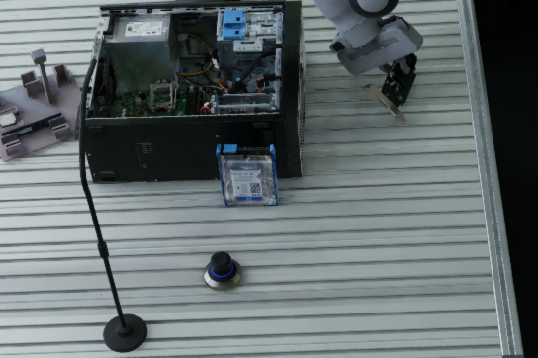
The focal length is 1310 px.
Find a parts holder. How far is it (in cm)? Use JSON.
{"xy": [46, 98], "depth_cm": 290.2}
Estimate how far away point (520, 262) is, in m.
3.511
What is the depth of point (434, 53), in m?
2.926
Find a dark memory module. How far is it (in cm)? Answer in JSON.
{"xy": [25, 128], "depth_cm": 281.0}
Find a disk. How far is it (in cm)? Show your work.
Location: (239, 182)
Opposite edges: (219, 175), (276, 175)
Size in the image = 276 − 219 = 57 px
Real size ≈ 11.7 cm
Distance = focal length × real size / size in the image = 1310 × 11.7 / 57 = 268.9 cm
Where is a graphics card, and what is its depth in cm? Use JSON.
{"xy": [395, 84], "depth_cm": 279.5}
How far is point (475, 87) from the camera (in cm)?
286.3
